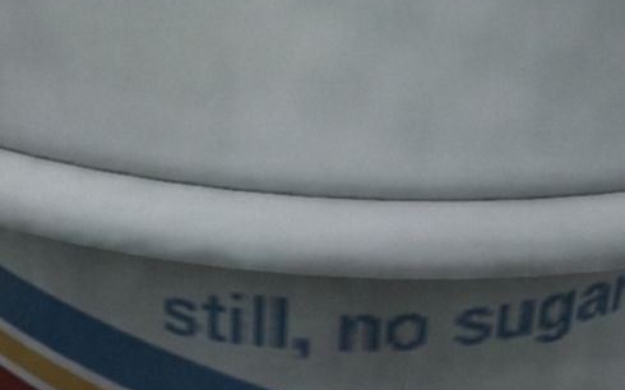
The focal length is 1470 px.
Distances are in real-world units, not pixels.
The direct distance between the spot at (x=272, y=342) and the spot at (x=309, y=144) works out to 2 cm.
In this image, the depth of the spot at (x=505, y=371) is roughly 8 cm.
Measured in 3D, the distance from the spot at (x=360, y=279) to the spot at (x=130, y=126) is 2 cm.
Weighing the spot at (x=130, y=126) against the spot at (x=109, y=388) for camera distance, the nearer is the spot at (x=130, y=126).
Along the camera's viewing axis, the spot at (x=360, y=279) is 7 cm out.
